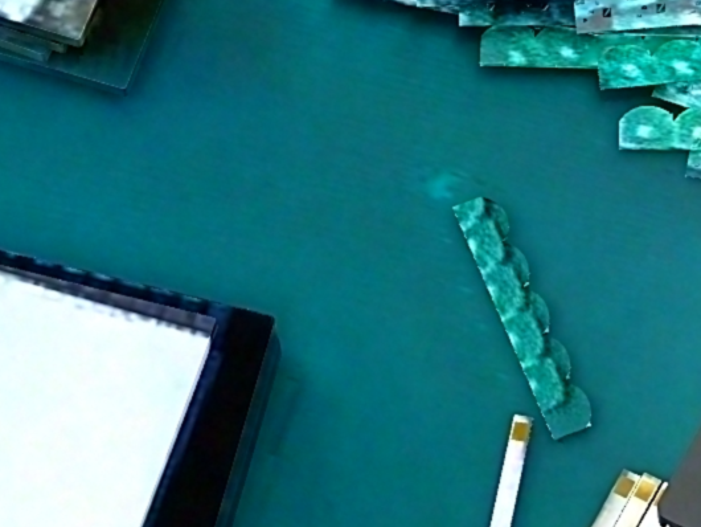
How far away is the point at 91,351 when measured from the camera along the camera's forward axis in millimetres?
1827

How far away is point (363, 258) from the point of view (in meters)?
1.892

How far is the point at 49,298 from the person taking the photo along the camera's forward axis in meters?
1.841

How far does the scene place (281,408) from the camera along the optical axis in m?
1.861

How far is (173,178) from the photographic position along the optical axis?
191.9 cm

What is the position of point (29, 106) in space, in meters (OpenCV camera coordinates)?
(-0.159, -0.078, 1.943)

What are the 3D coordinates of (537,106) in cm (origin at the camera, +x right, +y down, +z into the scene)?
(9.2, -7.7, 192.1)

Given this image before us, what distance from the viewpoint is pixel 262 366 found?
183.0cm

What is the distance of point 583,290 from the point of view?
187.5cm

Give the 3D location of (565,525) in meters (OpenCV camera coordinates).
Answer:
(0.100, 0.122, 1.823)

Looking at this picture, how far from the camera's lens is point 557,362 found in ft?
6.092

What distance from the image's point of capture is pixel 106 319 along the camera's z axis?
1.834 metres
